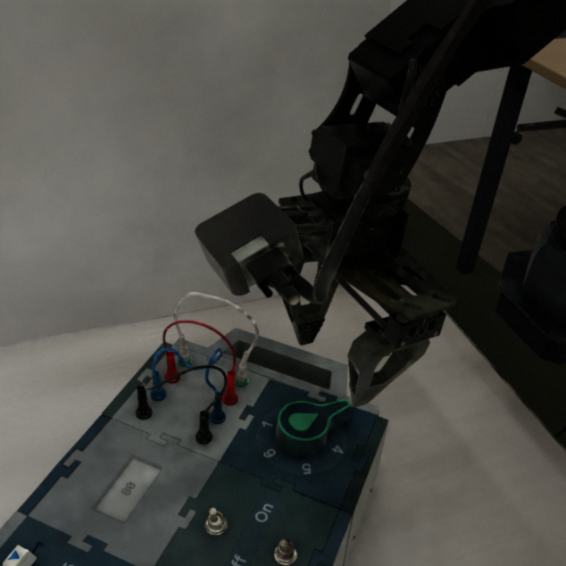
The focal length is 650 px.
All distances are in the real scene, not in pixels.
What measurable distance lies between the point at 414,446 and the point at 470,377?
5.02 inches

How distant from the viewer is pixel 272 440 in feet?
1.739

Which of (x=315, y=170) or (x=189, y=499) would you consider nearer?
(x=315, y=170)

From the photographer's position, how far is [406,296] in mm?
390

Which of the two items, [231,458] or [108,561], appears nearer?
[108,561]

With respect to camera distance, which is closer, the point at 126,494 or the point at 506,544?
the point at 126,494

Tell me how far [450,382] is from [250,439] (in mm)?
283

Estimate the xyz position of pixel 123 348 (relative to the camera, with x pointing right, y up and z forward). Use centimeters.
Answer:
(-17.9, -7.4, 73.0)

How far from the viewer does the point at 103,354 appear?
721mm

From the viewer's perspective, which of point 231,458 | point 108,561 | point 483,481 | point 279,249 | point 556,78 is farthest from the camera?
point 556,78

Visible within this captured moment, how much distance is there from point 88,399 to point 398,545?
335 millimetres

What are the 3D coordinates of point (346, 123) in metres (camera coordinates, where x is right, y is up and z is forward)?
(0.040, 0.099, 0.403)

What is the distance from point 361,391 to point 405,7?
24.4 centimetres

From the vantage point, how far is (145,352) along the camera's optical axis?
728 millimetres

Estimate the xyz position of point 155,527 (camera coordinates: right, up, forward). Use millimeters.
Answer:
(-91, -174, 463)

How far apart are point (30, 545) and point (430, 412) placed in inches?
15.98

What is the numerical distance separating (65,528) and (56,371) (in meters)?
0.266

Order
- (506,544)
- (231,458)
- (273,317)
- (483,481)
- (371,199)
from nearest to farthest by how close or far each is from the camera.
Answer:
(371,199), (231,458), (506,544), (483,481), (273,317)

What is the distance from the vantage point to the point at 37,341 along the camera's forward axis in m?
0.731

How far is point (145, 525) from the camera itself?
0.464 m

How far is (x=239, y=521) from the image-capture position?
0.470 m

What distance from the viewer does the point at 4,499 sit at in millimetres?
572

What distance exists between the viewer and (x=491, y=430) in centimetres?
66.6
